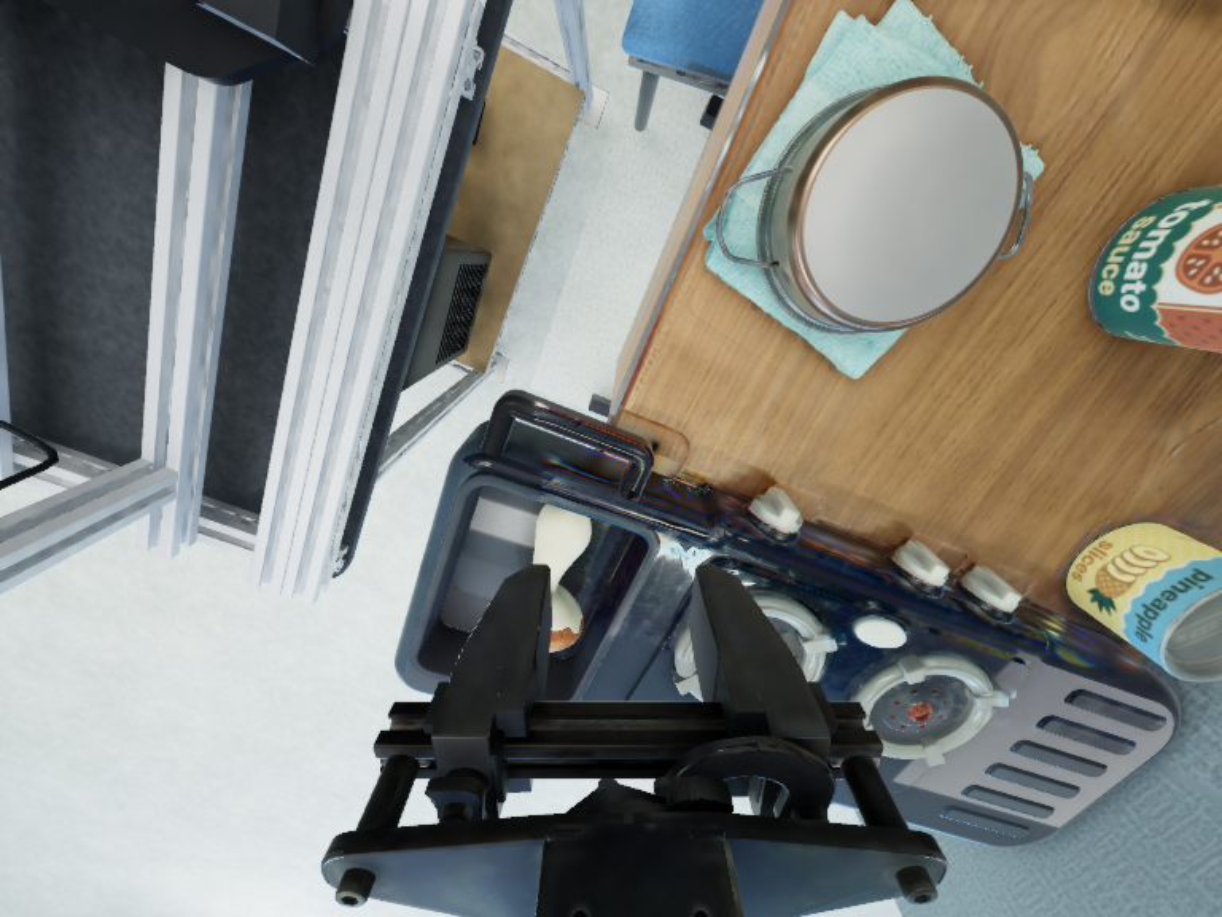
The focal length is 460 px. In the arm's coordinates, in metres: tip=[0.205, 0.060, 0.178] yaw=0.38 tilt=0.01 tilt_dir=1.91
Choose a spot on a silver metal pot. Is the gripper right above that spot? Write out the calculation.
Silver metal pot: at (837, 204)
Where the gripper would land: (616, 438)
Error right in the picture: about 0.084 m
Error up in the picture: about 0.110 m
Picture right, in the arm's axes = (cos(yaw), sin(yaw)) = (cos(0.38), sin(0.38)) = (0.929, 0.371)
Picture up, in the arm's axes = (-sin(yaw), cos(yaw)) = (-0.371, 0.929)
Move = error right * picture right + error up * picture up = 0.084 * (0.929, 0.371) + 0.110 * (-0.371, 0.929) = (0.037, 0.133) m
Goal = tip + move = (0.205, 0.060) + (0.037, 0.133) = (0.242, 0.193) m
Length of the move = sqrt(0.037^2 + 0.133^2) = 0.138 m
Lined up (within 0.02 m)? 0.138 >= 0.02, so no
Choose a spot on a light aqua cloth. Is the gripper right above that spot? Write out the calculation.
Light aqua cloth: at (895, 46)
Where the gripper would land: (616, 438)
Error right in the picture: about 0.109 m
Error up in the picture: about 0.168 m
Picture right, in the arm's axes = (cos(yaw), sin(yaw)) = (cos(0.38), sin(0.38)) = (0.929, 0.371)
Picture up, in the arm's axes = (-sin(yaw), cos(yaw)) = (-0.371, 0.929)
Move = error right * picture right + error up * picture up = 0.109 * (0.929, 0.371) + 0.168 * (-0.371, 0.929) = (0.039, 0.197) m
Goal = tip + move = (0.205, 0.060) + (0.039, 0.197) = (0.244, 0.257) m
Length of the move = sqrt(0.039^2 + 0.197^2) = 0.201 m
Lined up (within 0.02 m)? 0.201 >= 0.02, so no
